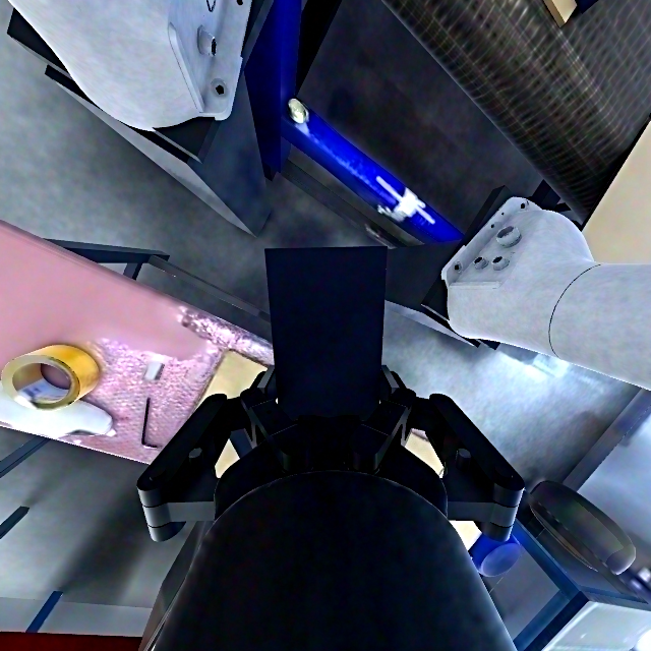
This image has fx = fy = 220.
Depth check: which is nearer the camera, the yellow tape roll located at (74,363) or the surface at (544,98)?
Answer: The surface at (544,98)
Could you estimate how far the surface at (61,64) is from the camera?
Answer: 215 mm
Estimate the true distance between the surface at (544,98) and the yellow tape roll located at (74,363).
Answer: 872 mm
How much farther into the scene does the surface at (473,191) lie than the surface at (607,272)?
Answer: 969 mm
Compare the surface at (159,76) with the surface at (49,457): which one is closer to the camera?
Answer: The surface at (159,76)
